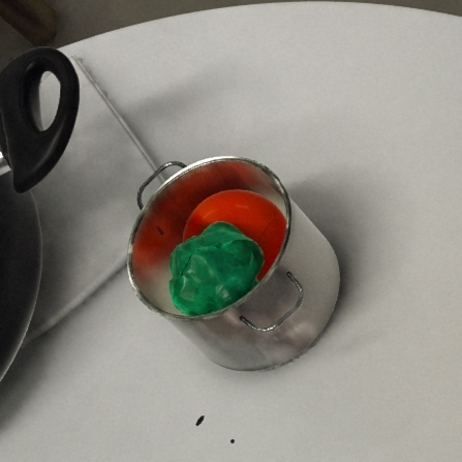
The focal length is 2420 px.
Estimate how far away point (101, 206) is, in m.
1.36
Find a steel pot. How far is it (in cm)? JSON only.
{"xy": [279, 330], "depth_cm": 122.4}
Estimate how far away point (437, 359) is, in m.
1.20
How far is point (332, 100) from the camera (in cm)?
132.1
